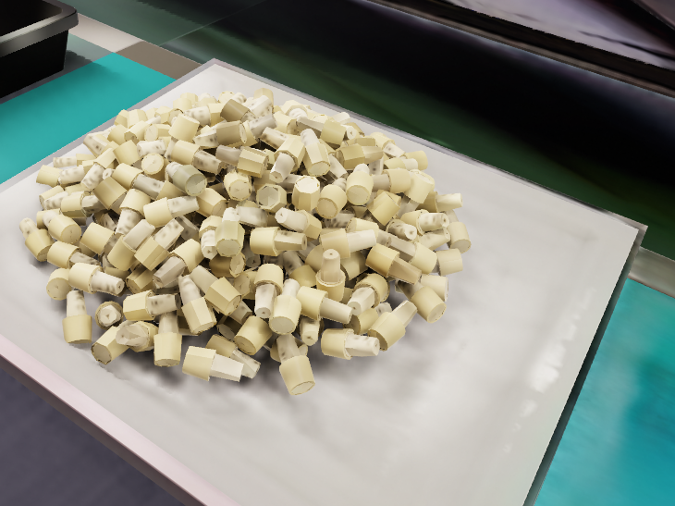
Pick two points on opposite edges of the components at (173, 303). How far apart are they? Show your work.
Actual size ≈ 10.5 cm
Edges: (171, 220), (175, 365)
Size in pixels = √((175 − 171)² + (365 − 220)²) = 145 px
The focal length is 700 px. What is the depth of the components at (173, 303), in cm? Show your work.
Distance from the camera = focal length × actual size ÷ size in pixels = 700 × 10.5 ÷ 145 = 50.7 cm
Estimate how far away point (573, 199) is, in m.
0.671
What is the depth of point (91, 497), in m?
1.156
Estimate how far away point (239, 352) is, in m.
0.498
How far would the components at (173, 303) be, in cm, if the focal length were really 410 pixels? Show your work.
Distance from the camera = focal length × actual size ÷ size in pixels = 410 × 10.5 ÷ 145 = 29.7 cm
